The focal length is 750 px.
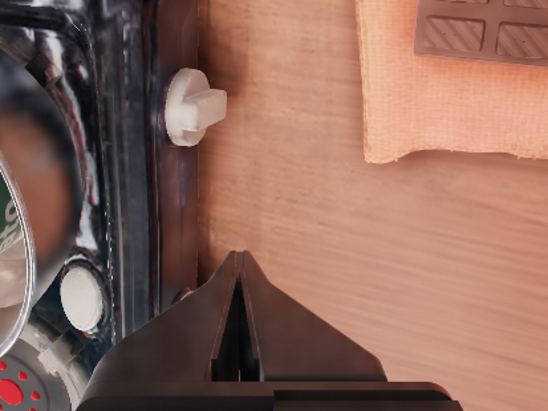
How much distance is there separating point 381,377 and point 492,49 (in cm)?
12.7

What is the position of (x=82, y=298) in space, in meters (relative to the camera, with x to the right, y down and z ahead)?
(-0.071, 0.035, 0.274)

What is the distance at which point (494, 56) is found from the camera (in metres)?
0.22

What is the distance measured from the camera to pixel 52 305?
0.957 ft

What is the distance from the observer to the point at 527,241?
26.0 cm

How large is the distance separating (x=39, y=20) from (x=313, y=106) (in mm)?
97

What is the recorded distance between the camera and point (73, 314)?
0.28m

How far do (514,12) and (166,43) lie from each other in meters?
0.11

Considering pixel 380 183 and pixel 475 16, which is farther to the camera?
pixel 380 183

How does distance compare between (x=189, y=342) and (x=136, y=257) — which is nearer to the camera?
(x=189, y=342)

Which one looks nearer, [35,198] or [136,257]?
[35,198]

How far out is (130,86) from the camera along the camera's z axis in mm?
238

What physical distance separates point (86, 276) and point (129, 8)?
0.329 ft

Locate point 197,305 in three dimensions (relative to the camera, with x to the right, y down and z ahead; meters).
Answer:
(-0.016, 0.021, 0.155)

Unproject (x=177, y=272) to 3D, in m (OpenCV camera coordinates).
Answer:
(-0.037, 0.026, 0.287)

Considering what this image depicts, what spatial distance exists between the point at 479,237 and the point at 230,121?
9.9cm

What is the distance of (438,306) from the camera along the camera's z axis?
0.28 meters

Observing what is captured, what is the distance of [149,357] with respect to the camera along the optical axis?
0.13 metres

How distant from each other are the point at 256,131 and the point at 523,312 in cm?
11.6

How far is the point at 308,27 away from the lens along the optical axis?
0.25 meters

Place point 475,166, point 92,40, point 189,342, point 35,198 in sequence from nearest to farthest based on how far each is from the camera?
1. point 189,342
2. point 35,198
3. point 92,40
4. point 475,166

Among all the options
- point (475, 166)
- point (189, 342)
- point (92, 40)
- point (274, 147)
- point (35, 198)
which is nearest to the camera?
point (189, 342)

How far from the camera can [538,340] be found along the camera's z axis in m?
0.27
